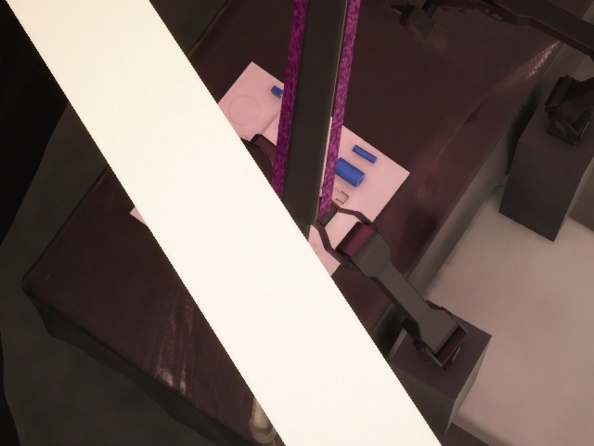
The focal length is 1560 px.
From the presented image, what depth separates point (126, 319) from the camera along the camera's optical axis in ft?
9.650

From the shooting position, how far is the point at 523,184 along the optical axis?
10.561 feet

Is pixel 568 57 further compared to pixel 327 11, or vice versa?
pixel 568 57

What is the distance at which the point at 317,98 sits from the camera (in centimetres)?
224.9

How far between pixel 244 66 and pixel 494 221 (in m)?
0.758

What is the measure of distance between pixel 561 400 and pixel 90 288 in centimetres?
108.5

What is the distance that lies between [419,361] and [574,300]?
670mm

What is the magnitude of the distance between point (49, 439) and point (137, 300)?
827 mm

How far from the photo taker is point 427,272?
311.9cm

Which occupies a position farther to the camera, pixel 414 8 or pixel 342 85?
pixel 414 8

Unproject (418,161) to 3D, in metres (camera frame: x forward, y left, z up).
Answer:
(2.994, -0.233, 0.119)

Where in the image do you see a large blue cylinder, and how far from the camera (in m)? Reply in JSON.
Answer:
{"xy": [342, 170], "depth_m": 2.958}

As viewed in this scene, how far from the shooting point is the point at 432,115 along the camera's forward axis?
301.7 centimetres

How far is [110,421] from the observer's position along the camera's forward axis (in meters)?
3.646

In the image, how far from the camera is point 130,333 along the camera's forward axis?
293.3 cm

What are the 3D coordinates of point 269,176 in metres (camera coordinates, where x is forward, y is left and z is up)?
(2.676, 0.047, 0.081)

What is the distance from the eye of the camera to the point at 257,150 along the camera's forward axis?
270.3 centimetres

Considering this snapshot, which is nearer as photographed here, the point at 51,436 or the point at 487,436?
the point at 487,436
